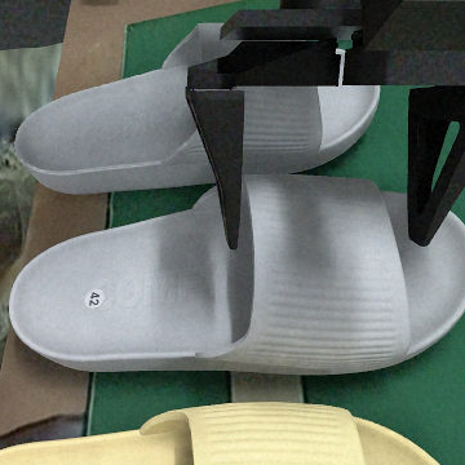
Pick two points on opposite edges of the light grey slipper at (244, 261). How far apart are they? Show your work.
True size ≈ 10.4 cm
Endpoints: (244, 174), (244, 371)
Size in the image = 371 - 174 = 197 px
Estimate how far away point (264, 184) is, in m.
0.261
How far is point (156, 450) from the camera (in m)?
0.252
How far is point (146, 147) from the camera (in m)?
0.361
